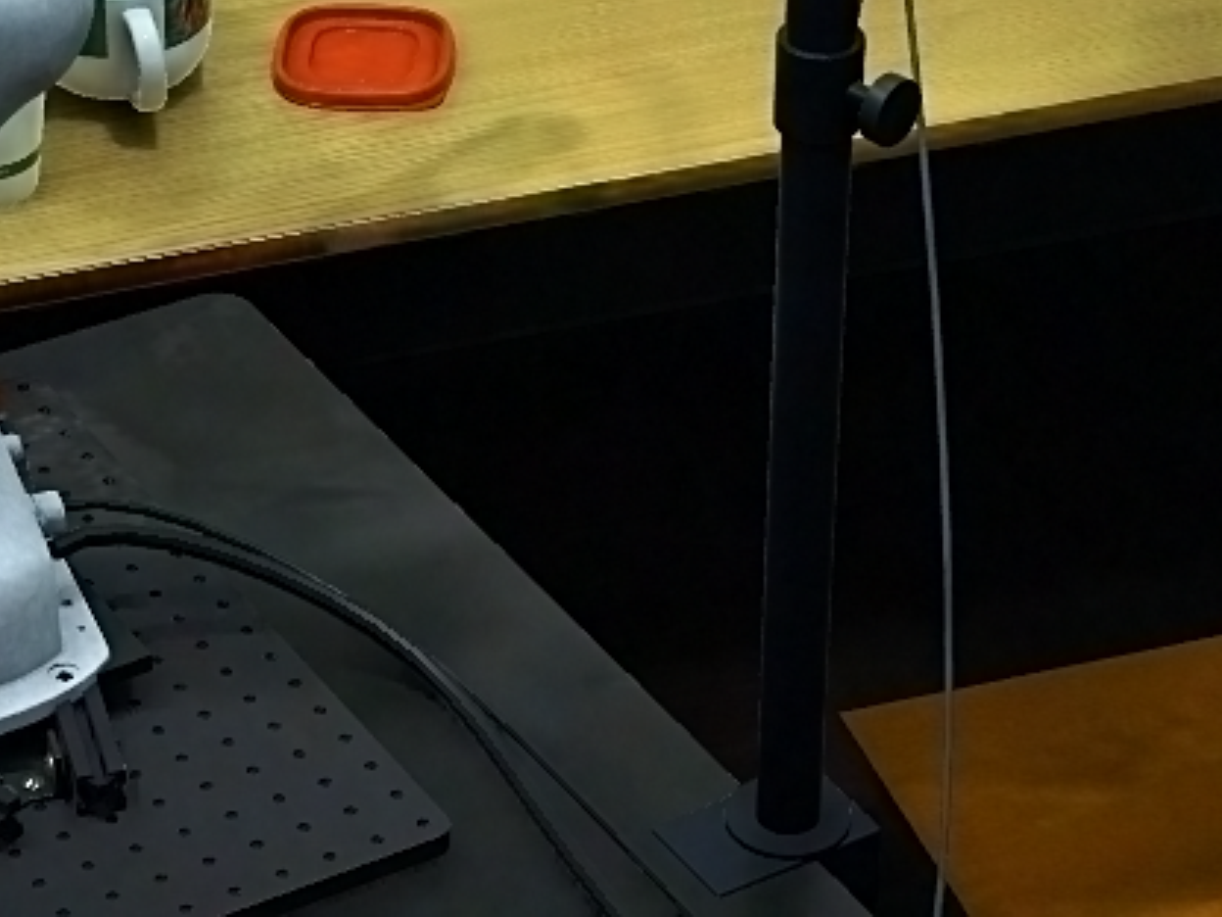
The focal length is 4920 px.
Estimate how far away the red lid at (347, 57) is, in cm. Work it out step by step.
Actual size ≈ 11.3 cm
Opposite edges: (273, 57), (455, 57)
Size in the image = 455 − 273 = 182 px
Depth = focal length × actual size ÷ size in the image = 4920 × 11.3 ÷ 182 = 305.5 cm
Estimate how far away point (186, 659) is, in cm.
245.6
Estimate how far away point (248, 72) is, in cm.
307.4
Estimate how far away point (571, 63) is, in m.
3.086
